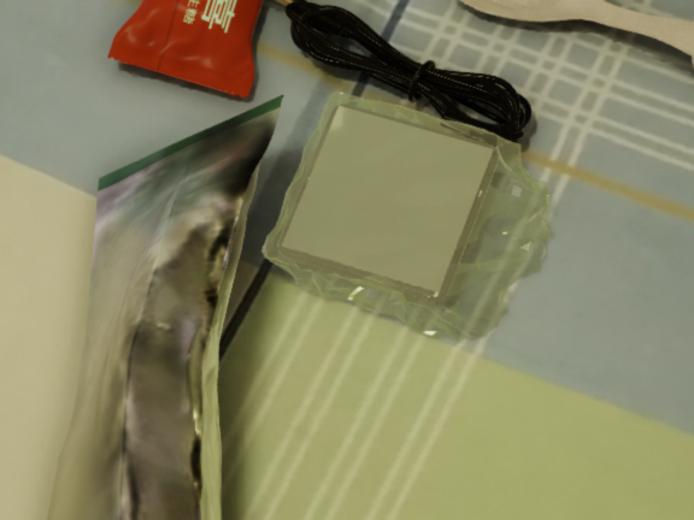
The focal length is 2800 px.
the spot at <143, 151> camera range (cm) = 91
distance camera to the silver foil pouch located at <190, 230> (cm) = 83
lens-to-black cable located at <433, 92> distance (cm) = 90
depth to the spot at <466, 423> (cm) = 87
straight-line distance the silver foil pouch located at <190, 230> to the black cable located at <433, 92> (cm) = 11
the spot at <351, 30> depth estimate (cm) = 91
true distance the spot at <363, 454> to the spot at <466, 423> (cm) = 3
